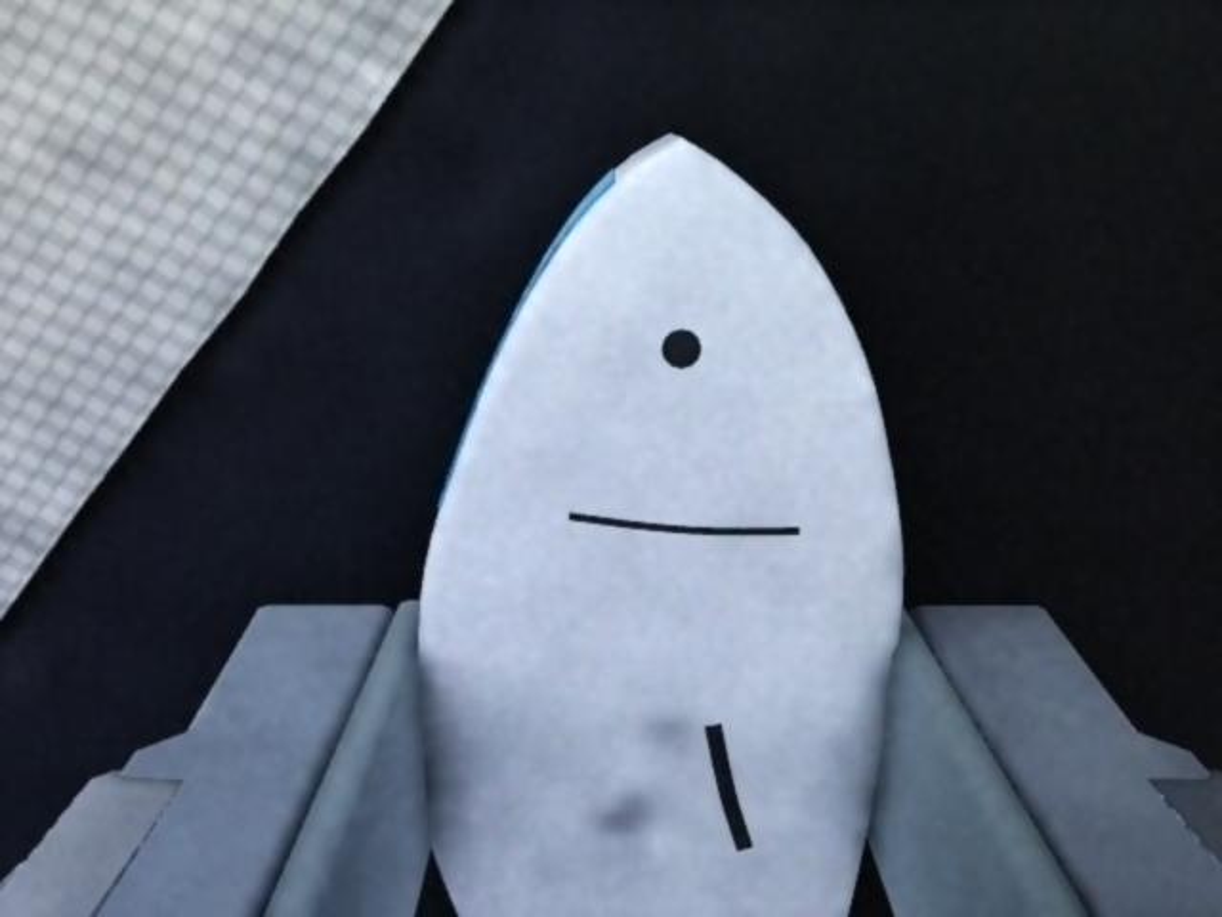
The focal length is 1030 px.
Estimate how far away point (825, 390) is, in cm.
6.1
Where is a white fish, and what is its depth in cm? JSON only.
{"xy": [659, 363], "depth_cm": 6.0}
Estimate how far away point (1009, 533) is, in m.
0.100
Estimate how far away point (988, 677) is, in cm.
6.2
